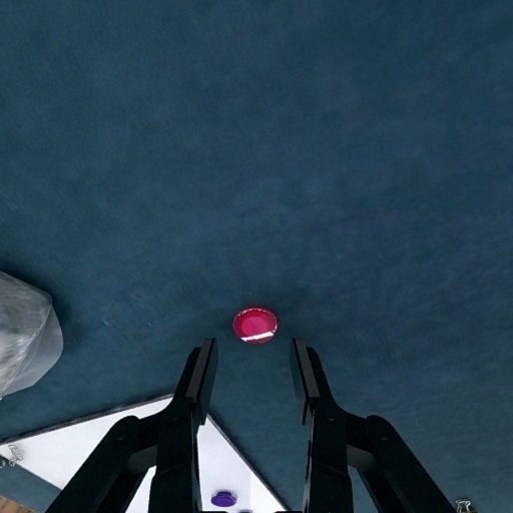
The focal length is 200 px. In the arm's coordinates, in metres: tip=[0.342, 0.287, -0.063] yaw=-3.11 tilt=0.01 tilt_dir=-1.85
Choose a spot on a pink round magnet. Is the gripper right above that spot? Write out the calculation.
Pink round magnet: pixel (257, 321)
Where the gripper would land: (254, 334)
Gap right in the picture ≈ 0.002 m
Gap up in the picture ≈ 0.012 m
Picture right, in the arm's axes = (cos(yaw), sin(yaw)) = (cos(-3.11), sin(-3.11)) = (-1.000, -0.032)
Picture up, in the arm's axes = (-sin(yaw), cos(yaw)) = (0.032, -1.000)
Move = gap right · picture right + gap up · picture up = 0.002 · (-1.000, -0.032) + 0.012 · (0.032, -1.000) = (-0.002, -0.012) m
Goal = tip + move = (0.342, 0.287) + (-0.002, -0.012) = (0.340, 0.275) m
Length of the move = √((-0.002)² + (-0.012)²) = 0.012 m
Lined up (within 0.02 m)? 0.012 < 0.02, so yes
